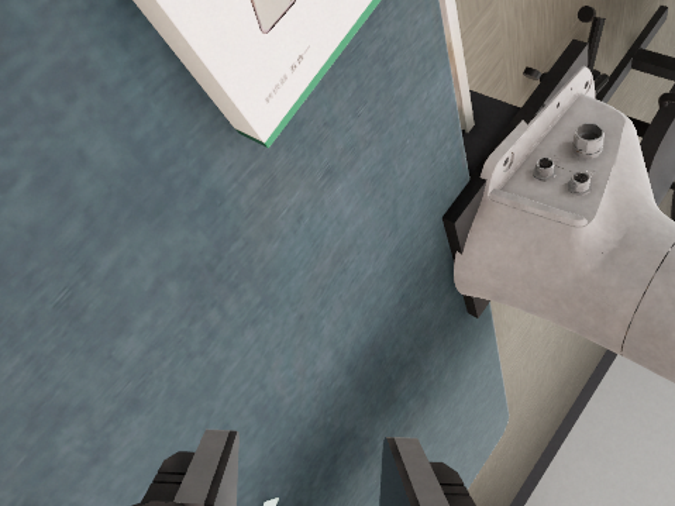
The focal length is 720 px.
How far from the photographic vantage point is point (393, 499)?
0.137 metres

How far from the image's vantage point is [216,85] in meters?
0.288

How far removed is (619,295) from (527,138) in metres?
0.142

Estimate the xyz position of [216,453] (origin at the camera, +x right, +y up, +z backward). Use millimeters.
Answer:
(-23, -38, -137)

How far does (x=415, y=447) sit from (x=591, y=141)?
0.470m

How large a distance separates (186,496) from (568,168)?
51.0 cm

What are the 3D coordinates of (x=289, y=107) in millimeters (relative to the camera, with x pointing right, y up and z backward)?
(-22, 66, -323)

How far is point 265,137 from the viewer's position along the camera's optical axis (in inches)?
12.58

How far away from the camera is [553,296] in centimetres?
56.1

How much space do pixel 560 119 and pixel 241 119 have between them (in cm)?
38.0

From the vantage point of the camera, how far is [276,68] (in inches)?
12.03

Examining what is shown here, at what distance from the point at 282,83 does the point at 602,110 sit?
15.15 inches

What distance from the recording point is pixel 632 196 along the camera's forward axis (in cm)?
55.6

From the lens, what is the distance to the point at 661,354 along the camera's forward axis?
52.3 centimetres

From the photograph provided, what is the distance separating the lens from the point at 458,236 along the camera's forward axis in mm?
563

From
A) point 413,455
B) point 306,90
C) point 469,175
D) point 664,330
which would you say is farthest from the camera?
point 469,175

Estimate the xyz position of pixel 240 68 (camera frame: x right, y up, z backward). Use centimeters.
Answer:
(-4.0, 7.5, -28.9)

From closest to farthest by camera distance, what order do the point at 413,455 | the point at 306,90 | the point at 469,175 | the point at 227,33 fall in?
the point at 413,455, the point at 227,33, the point at 306,90, the point at 469,175

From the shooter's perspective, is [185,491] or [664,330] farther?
[664,330]

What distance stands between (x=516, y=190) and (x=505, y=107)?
0.282 ft

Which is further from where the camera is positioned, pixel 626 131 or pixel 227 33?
pixel 626 131

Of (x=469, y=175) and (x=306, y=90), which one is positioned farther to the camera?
(x=469, y=175)

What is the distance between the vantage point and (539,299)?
1.874 ft
